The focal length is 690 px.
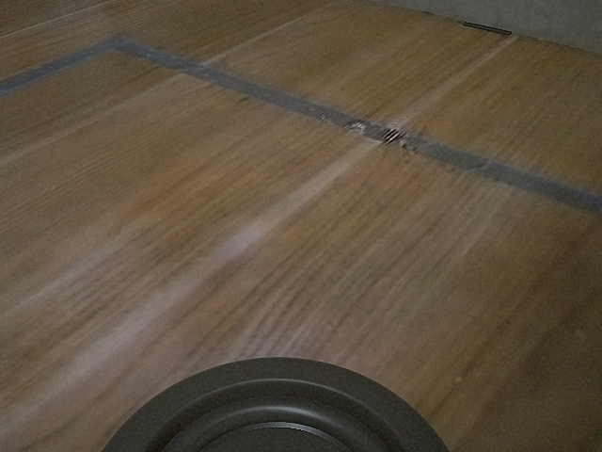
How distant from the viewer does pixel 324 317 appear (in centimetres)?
32.1

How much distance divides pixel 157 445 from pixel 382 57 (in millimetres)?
465

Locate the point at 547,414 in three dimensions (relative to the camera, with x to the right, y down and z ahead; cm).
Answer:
(9.9, 7.6, 27.7)

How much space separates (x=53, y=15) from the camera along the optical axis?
0.64m

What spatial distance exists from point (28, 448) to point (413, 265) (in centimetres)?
19.5

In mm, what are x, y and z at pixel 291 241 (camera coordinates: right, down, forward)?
(-5, 8, 367)

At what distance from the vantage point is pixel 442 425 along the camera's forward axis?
10.74 inches

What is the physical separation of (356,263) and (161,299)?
0.10 m

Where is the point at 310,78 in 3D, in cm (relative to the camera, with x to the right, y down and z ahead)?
(0.8, -11.3, 53.0)

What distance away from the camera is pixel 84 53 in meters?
0.57

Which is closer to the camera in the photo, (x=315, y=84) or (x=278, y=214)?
(x=278, y=214)

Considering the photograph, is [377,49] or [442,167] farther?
[377,49]

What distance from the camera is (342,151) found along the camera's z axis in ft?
1.45

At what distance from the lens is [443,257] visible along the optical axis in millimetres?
357

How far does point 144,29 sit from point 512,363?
0.45m

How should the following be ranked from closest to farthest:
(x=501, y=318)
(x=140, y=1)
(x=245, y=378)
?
(x=245, y=378) → (x=501, y=318) → (x=140, y=1)

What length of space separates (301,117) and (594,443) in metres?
0.29

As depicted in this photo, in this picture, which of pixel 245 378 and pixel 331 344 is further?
pixel 331 344

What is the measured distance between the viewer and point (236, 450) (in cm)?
14.8

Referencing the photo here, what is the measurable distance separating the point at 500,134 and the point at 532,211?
89 mm

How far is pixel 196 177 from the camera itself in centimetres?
41.6

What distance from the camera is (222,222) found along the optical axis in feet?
1.25

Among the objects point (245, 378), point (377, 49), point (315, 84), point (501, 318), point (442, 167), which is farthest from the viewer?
point (377, 49)
